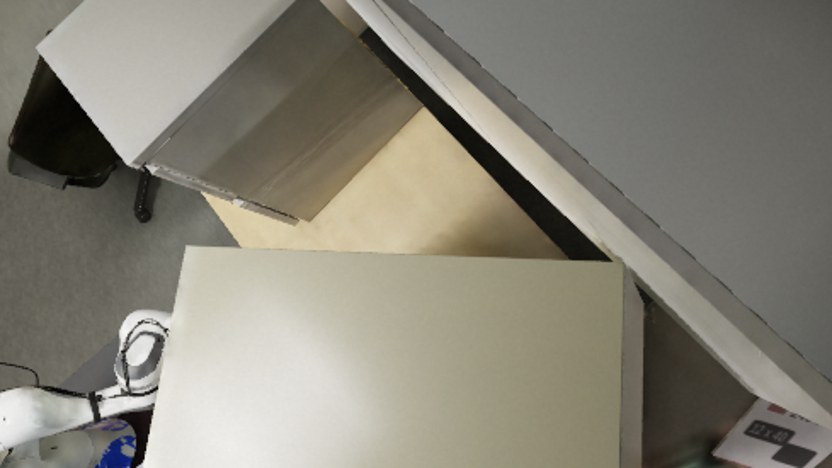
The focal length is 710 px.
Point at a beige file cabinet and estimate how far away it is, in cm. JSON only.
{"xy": [416, 388], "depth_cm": 101.3}
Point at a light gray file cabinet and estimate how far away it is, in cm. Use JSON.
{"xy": [247, 62], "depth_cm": 137.7}
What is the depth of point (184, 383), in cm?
108.5
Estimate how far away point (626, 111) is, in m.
0.60
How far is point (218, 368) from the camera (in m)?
1.08
